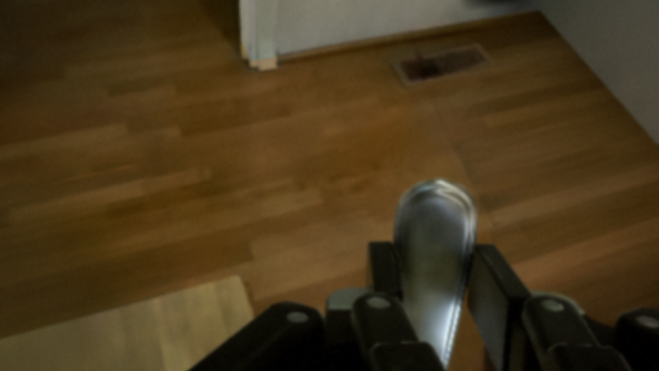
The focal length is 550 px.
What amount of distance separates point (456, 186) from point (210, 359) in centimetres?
8.6

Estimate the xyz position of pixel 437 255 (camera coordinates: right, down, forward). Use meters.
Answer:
(0.032, 0.021, 0.162)

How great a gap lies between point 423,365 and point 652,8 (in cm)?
201.3

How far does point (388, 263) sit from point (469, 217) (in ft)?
0.094

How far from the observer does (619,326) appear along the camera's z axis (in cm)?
11.8

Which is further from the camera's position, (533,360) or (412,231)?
(412,231)

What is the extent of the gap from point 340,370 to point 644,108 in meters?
2.054

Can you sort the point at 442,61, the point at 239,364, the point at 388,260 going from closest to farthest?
the point at 239,364 < the point at 388,260 < the point at 442,61

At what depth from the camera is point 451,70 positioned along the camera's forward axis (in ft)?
6.415

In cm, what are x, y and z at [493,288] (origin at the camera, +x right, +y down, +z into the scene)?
(4.3, 2.7, 14.4)

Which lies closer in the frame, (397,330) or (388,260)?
(397,330)

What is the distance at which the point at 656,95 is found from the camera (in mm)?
1799

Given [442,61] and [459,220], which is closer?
[459,220]

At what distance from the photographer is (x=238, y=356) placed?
0.103 meters

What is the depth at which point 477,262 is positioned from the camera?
0.521 feet

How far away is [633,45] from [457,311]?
1995 mm

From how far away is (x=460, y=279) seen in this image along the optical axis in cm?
16.4

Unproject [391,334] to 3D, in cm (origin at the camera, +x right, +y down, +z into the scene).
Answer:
(1.2, 3.0, 11.0)

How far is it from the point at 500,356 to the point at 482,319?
1.7 centimetres

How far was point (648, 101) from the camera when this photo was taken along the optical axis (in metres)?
1.831

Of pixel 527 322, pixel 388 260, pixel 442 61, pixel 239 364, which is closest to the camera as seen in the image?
pixel 239 364

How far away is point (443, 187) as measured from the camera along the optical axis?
0.157 meters

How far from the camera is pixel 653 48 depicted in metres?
1.769
